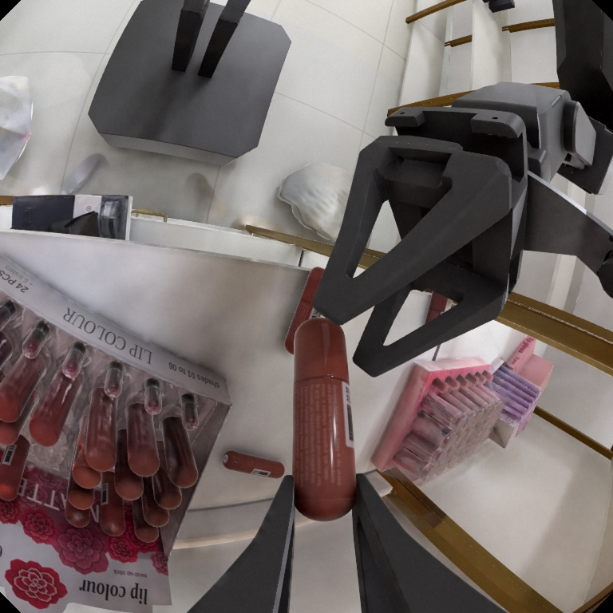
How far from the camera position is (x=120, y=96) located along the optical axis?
607 mm

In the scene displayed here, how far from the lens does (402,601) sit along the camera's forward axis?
0.106ft

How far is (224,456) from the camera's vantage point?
0.26 meters

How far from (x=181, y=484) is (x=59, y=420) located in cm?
9.1

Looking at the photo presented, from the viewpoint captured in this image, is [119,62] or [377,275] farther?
[119,62]

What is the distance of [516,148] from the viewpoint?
0.261 feet

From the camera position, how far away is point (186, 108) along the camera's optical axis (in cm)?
72.6

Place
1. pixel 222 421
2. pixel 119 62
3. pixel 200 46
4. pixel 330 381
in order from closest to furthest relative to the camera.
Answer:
pixel 330 381
pixel 222 421
pixel 119 62
pixel 200 46

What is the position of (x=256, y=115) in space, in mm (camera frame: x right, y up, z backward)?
(-172, 661, -837)

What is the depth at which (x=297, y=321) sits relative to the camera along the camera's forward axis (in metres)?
0.24

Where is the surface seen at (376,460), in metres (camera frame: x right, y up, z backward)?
(0.107, -0.236, -0.392)

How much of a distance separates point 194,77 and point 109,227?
64.0 centimetres

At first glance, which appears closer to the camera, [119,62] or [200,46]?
[119,62]

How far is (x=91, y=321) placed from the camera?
0.16 meters

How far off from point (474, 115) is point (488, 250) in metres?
0.06

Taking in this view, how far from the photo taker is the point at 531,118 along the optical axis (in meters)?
0.10
